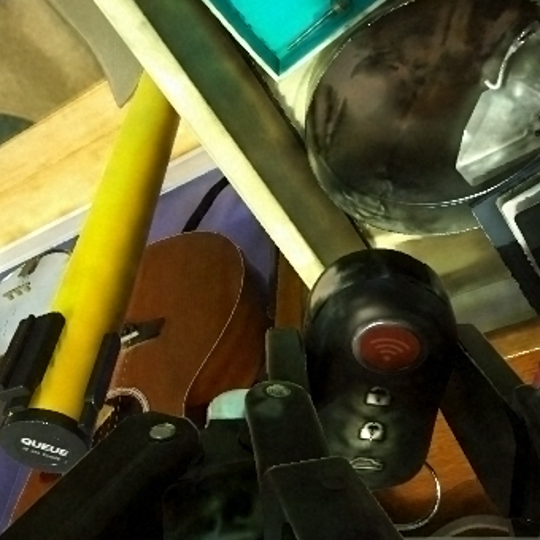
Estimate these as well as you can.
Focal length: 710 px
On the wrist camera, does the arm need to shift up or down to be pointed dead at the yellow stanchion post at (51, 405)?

down

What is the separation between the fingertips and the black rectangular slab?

roughly 9.1 in

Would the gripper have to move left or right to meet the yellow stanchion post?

left

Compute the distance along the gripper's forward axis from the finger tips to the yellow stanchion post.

roughly 11.7 in

